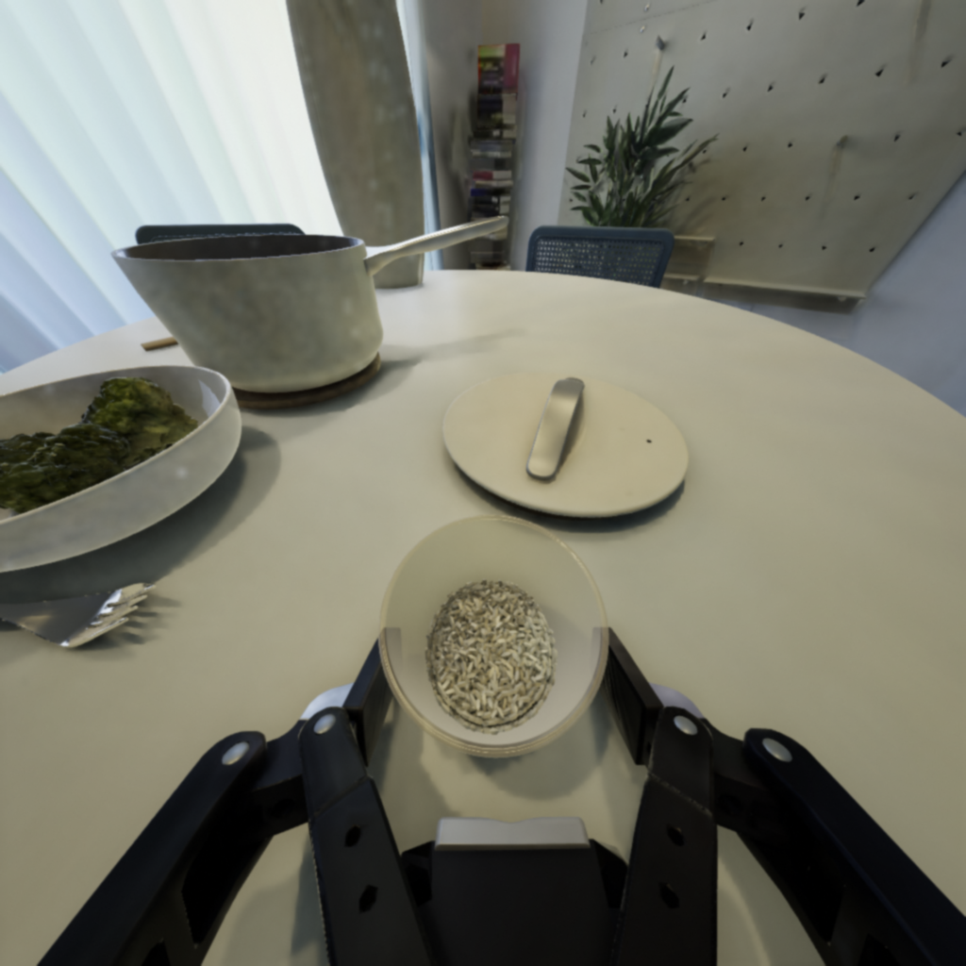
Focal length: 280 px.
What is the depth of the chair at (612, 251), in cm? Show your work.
Actual size ≈ 45.9 cm
Edges: (528, 241), (668, 259)
Apparent size = √((668 − 528)² + (259 − 241)²) = 141 px
Depth = focal length × actual size / apparent size = 280 × 45.9 / 141 = 91.1 cm
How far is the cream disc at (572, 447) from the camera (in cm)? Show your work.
Actual size ≈ 18.9 cm
Edges: (442, 429), (688, 464)
Apparent size = √((688 − 442)² + (464 − 429)²) = 248 px
Depth = focal length × actual size / apparent size = 280 × 18.9 / 248 = 21.3 cm
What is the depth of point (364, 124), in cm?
48.3
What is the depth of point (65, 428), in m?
0.169
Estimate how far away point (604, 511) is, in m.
0.174
